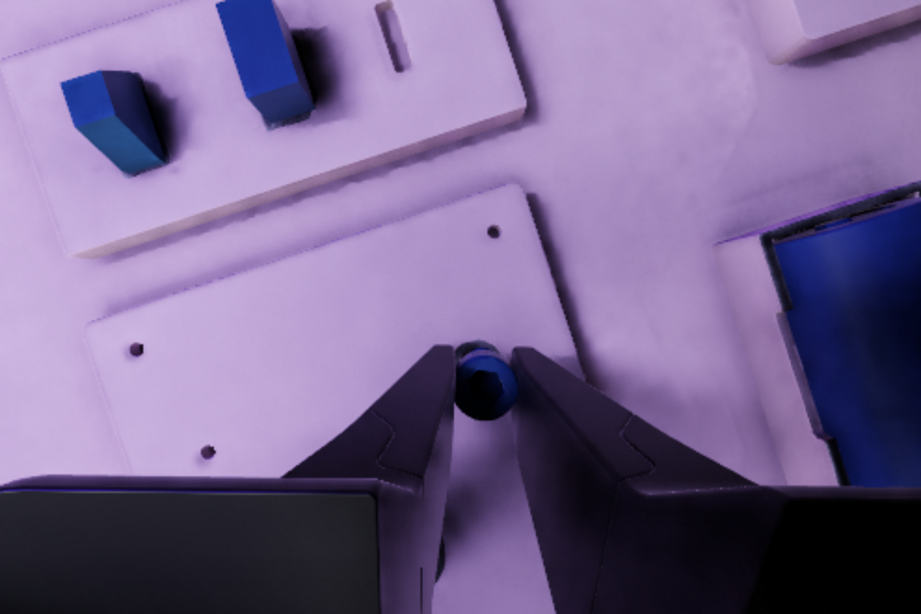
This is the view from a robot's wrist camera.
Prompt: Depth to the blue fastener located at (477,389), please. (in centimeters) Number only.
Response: 10.4

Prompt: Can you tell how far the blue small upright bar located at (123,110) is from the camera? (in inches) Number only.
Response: 4.5

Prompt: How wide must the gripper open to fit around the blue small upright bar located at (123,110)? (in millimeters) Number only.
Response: 17

